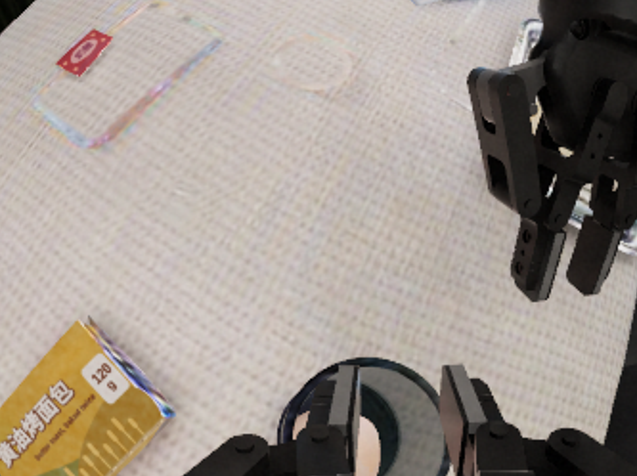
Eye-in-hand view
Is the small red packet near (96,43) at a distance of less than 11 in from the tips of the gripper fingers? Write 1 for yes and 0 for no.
0
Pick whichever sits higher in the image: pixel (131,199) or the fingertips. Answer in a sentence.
In the image, pixel (131,199) appears higher than the fingertips.
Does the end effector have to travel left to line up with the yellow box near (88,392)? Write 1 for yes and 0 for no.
1
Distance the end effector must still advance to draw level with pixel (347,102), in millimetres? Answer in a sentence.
Pixel (347,102) lies ahead of the gripper tips, along the gripper axis, by 279 mm.
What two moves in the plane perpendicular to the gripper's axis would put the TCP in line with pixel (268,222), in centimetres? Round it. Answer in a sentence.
The in-plane displacement from the gripper axis to pixel (268,222) amounts to 9 cm to the left and 2 cm up.
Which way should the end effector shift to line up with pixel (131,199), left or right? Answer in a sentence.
Horizontally, pixel (131,199) is offset from the gripper to the left.
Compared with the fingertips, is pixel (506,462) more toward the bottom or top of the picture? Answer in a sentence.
Pixel (506,462) is nearer the bottom of the picture than the fingertips.
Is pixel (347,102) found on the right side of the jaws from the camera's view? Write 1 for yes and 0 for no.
0
